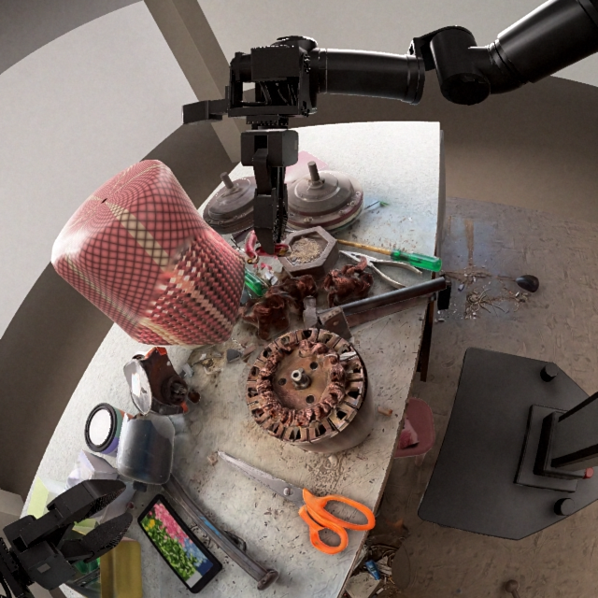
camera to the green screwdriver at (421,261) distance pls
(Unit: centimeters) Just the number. 48.4
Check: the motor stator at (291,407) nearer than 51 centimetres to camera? yes
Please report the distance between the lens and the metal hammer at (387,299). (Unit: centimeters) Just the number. 46.4
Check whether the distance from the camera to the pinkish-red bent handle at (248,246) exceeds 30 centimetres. yes
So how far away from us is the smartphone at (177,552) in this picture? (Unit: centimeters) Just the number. 32.7
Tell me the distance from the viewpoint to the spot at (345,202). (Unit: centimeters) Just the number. 59.2
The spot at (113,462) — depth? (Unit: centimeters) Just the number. 46.4
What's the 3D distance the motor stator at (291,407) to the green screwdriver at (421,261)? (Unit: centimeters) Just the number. 32.9
